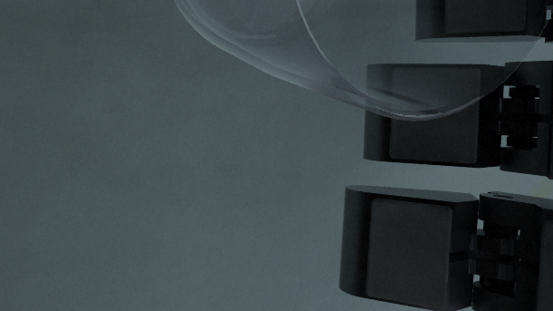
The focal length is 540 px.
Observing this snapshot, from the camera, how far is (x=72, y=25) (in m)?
0.154

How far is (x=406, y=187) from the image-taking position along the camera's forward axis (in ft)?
0.838

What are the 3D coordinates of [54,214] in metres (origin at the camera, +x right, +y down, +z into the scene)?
(-0.071, 0.019, 0.168)

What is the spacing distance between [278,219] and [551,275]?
0.350 ft

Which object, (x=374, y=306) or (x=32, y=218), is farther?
(x=374, y=306)

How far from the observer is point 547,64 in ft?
0.494

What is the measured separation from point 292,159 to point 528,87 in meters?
0.089

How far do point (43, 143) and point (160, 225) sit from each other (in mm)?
51

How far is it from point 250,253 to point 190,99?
69mm

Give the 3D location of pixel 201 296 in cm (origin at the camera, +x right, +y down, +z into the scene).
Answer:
(-2.9, 5.4, 20.9)

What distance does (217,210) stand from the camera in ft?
0.661

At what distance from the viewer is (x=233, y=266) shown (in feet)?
0.699

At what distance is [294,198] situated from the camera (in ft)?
0.723

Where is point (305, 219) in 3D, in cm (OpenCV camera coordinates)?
(1.2, 2.6, 22.7)

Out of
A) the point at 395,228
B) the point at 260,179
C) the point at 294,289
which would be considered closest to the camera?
the point at 395,228

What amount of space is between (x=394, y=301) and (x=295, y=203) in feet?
0.257

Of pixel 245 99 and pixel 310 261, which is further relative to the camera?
pixel 310 261

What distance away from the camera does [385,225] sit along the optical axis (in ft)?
0.480

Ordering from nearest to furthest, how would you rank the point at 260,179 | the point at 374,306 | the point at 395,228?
1. the point at 395,228
2. the point at 260,179
3. the point at 374,306

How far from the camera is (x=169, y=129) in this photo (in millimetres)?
181

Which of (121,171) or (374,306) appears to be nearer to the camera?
(121,171)

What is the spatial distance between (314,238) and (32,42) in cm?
13.7

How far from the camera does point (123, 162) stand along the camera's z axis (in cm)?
17.6
